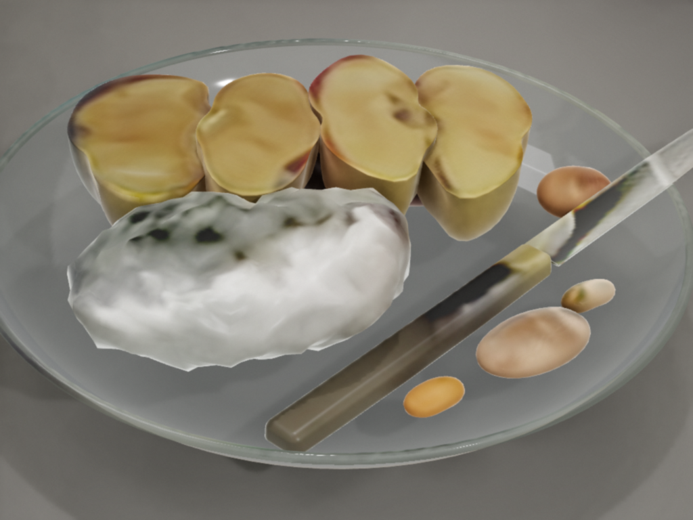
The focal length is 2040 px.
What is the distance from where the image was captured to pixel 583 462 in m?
0.574

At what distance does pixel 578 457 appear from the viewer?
576 mm

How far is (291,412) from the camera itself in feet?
1.822

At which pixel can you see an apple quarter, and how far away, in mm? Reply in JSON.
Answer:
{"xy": [466, 169], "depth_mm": 611}

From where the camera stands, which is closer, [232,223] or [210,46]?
[232,223]

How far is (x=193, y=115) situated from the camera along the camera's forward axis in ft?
2.099

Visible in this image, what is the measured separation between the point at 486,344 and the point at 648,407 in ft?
0.177

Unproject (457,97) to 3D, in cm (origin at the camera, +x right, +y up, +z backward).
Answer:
(3.5, 5.1, -64.4)

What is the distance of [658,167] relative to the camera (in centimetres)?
63.6

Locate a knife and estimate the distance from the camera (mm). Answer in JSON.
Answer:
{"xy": [329, 404], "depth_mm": 557}

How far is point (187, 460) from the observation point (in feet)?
1.873

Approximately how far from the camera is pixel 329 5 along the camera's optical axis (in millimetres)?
783

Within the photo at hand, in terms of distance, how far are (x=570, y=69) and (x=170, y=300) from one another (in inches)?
10.02

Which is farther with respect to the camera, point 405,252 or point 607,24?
point 607,24

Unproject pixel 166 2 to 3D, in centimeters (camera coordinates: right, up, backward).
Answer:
(-6.9, 9.8, -78.2)

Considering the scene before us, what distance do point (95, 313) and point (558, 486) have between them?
136 mm

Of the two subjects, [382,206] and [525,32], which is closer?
[382,206]

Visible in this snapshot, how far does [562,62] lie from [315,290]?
0.232 metres

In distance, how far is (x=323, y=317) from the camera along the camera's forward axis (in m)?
0.554
